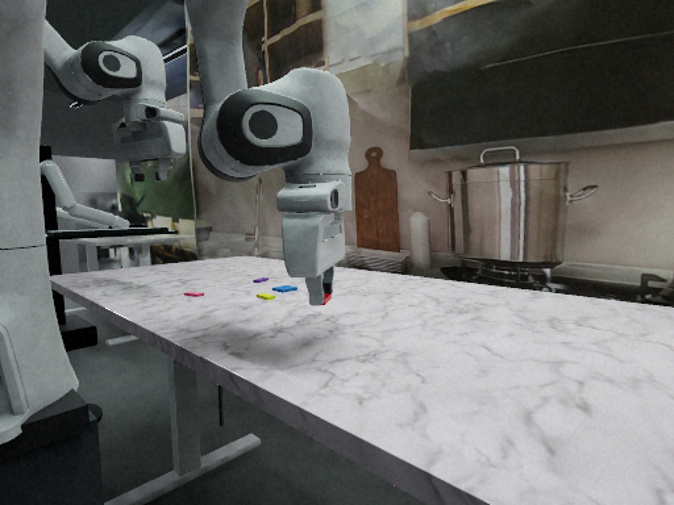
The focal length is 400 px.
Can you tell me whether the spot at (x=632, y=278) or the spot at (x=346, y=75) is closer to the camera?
spot at (x=632, y=278)
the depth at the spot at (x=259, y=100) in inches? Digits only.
17.6
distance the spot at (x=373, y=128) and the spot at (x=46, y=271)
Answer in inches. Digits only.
37.8
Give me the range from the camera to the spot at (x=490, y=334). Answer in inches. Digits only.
23.1
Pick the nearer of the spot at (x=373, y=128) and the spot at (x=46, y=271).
spot at (x=46, y=271)
